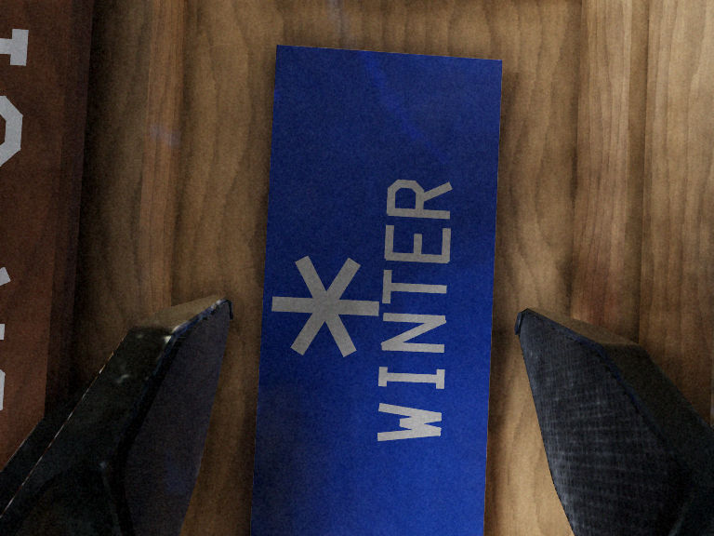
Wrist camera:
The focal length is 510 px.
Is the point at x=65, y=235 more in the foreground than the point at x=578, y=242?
Yes.
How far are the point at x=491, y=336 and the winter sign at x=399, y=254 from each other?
2.6 cm.
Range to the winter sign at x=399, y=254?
10.6 cm.
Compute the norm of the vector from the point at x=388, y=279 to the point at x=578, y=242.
4.3 cm.
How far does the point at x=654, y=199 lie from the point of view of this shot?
9.0 cm.
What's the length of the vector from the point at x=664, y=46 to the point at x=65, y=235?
10.2 cm.
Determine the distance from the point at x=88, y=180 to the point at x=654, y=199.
10.0 cm.
